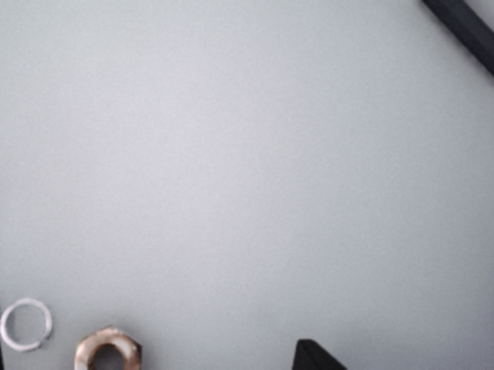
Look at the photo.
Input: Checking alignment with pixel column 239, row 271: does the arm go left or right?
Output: Right, as far as I can tell.
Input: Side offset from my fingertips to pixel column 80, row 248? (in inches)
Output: From here, 0.7 inches to the left.
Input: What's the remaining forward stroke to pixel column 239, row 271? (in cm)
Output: 3.8 centimeters along the approach axis.
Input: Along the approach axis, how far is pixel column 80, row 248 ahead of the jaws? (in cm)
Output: Approx. 4.2 centimeters.
